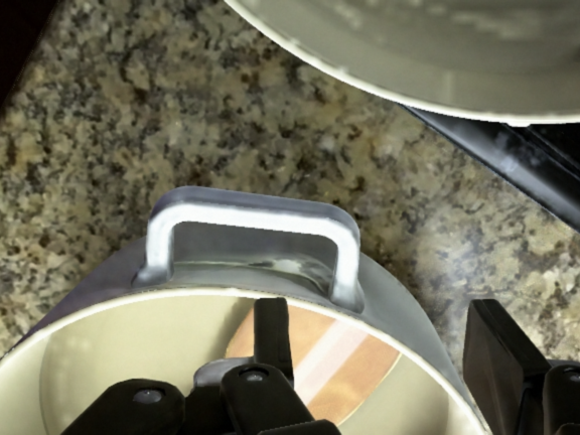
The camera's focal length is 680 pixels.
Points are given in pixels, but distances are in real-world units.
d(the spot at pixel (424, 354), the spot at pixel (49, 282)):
22.1 cm.
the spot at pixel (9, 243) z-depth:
37.6 cm.
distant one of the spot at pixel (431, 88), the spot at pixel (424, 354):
The spot at pixel (424, 354).
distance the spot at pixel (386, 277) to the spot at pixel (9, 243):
20.6 cm.
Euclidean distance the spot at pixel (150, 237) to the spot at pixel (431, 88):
11.3 cm.
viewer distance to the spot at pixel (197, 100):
34.3 cm.
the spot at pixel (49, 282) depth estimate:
38.3 cm.
